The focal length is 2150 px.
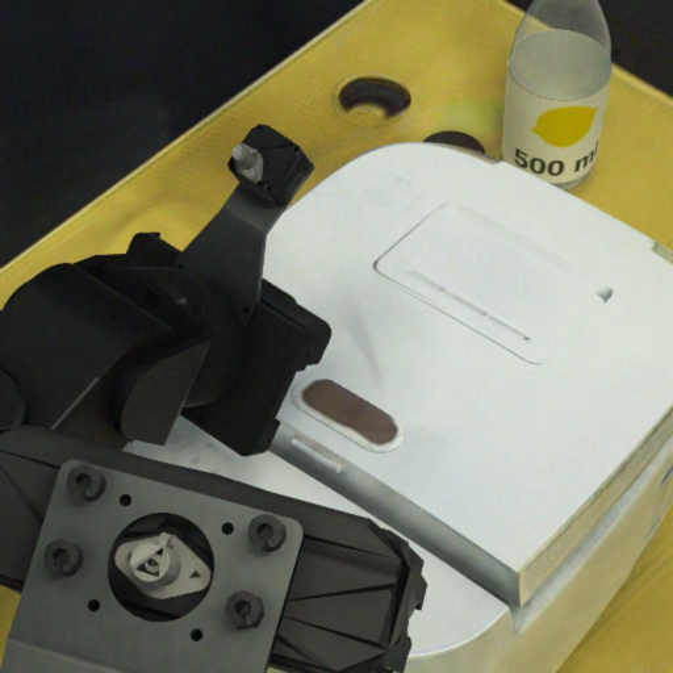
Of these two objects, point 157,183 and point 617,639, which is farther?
point 157,183

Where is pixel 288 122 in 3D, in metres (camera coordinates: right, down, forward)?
(-0.033, -0.145, 1.460)

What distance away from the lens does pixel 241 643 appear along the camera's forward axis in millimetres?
407

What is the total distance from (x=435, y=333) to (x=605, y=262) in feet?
0.363

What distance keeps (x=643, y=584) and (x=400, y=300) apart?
0.255m

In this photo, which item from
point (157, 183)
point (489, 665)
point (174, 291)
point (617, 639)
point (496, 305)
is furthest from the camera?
point (157, 183)

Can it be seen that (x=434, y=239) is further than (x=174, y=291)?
Yes

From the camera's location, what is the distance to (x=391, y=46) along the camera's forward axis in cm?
151.1

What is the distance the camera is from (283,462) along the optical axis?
103.4 cm

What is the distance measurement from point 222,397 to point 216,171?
47.9 centimetres

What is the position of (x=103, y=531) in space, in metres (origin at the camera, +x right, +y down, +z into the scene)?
(-0.045, 0.038, 0.415)

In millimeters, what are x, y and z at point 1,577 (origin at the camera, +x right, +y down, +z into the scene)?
(-66, 47, 421)

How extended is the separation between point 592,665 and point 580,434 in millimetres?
205

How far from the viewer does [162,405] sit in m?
0.903

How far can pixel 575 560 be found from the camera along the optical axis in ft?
3.444

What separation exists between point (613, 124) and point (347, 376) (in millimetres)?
487

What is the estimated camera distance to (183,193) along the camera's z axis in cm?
141.6

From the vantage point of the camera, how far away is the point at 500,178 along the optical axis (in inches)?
45.74

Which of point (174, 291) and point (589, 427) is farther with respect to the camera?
point (589, 427)

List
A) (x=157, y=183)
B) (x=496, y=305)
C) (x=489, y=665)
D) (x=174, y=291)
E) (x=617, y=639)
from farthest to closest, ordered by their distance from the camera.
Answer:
(x=157, y=183) → (x=617, y=639) → (x=496, y=305) → (x=489, y=665) → (x=174, y=291)

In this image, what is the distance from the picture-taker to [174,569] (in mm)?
409

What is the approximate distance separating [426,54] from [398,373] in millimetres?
510

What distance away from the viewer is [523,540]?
987 millimetres
